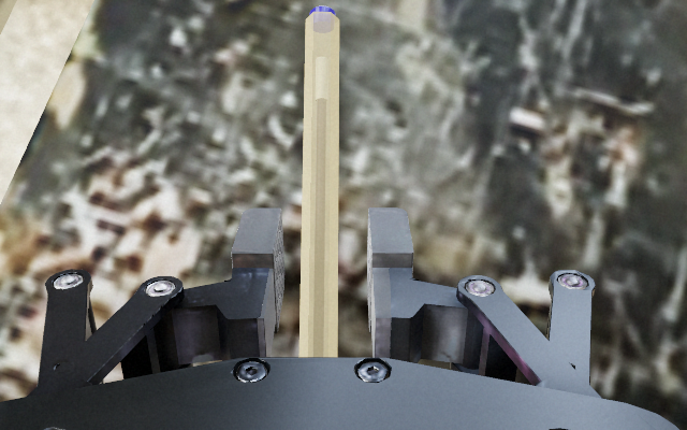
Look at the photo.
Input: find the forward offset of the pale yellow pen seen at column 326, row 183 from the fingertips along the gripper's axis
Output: It's 0.8 centimeters.
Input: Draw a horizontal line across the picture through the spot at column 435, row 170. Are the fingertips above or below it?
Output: The fingertips appear below the spot at column 435, row 170 in the picture.
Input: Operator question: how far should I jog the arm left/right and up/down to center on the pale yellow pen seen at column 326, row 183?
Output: Move 0.0 centimeters right and 1.1 centimeters up to align with the pale yellow pen seen at column 326, row 183.
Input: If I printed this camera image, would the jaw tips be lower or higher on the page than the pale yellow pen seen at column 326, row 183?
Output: In the camera image, the jaw tips appear lower than the pale yellow pen seen at column 326, row 183.
